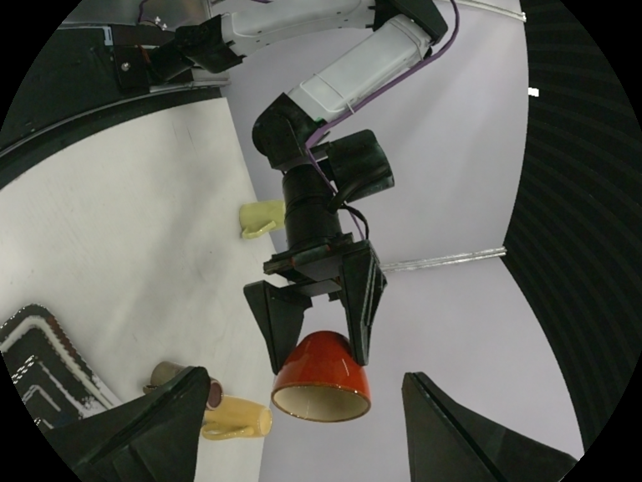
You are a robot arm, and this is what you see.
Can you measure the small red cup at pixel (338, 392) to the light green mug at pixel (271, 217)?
437 mm

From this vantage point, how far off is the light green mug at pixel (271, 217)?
537 mm

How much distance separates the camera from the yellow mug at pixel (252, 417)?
286 mm

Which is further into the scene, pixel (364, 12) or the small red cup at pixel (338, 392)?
pixel (364, 12)

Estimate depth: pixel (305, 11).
187 mm

